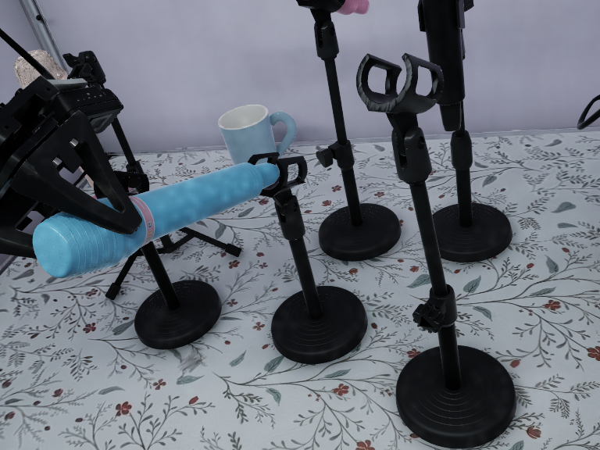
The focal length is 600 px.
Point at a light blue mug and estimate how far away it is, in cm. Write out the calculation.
Position in the image: (240, 123)
Endpoints: (223, 138), (296, 125)
Apparent size = sqrt((296 - 223)^2 + (138 - 125)^2) = 74 px
Real size ≈ 12.0 cm
Distance from the camera = focal length * real size / apparent size = 600 * 12.0 / 74 = 97.3 cm
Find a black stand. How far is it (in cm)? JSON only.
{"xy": [466, 222], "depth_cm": 76.2}
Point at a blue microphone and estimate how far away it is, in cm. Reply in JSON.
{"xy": [210, 196], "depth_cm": 45.8}
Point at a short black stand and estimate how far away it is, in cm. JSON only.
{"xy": [155, 321], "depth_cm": 74.8}
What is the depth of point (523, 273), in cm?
70.9
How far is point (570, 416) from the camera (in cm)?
55.0
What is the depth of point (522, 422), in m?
0.556
